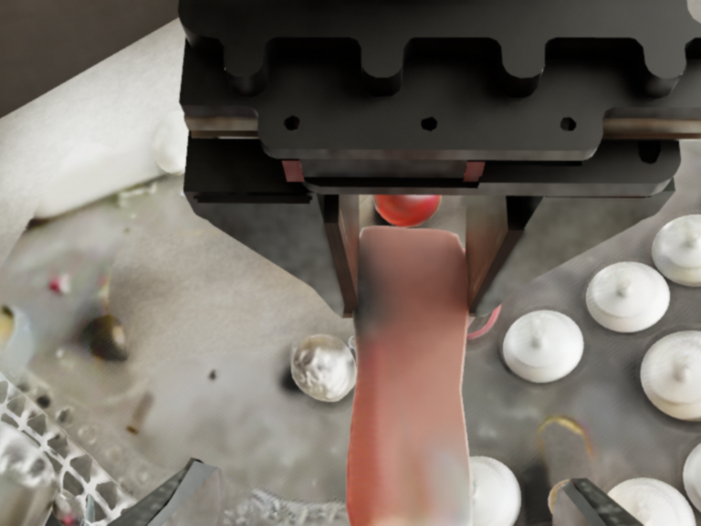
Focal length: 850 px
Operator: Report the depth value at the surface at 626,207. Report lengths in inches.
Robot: 5.7in
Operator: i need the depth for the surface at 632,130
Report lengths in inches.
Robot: 5.1in
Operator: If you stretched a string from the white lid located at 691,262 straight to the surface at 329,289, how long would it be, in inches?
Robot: 6.5in
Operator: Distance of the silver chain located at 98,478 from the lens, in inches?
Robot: 12.7in
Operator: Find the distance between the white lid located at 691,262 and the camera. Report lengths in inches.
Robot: 11.7in
